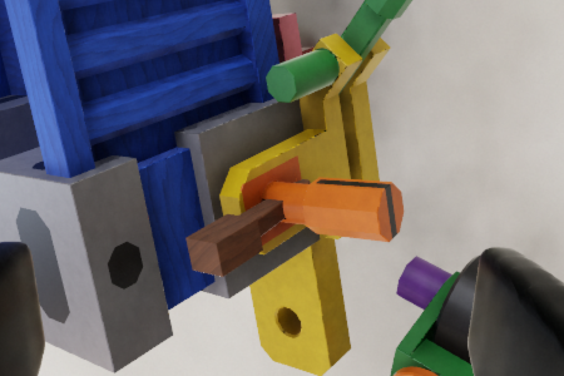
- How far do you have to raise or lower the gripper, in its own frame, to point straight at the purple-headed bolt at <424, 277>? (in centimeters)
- 13.5cm down
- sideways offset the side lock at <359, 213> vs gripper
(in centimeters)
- 3.3cm to the right
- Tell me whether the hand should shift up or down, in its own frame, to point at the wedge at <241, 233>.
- Down
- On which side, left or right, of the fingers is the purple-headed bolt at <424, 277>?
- Right
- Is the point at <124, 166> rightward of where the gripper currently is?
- Nope
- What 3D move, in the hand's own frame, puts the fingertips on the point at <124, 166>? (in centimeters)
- 4.5cm to the left, 3.1cm down, 11.5cm forward
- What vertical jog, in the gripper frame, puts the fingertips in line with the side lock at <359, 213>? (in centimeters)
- 4.9cm down
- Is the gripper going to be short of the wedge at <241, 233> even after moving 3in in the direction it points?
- Yep
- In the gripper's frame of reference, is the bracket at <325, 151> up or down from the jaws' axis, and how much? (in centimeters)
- 5.2cm down
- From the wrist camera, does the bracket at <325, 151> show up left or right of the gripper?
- Right
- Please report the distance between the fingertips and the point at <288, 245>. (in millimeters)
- Approx. 183mm
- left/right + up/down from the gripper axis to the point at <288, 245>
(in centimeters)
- 1.0cm to the right, 8.9cm down
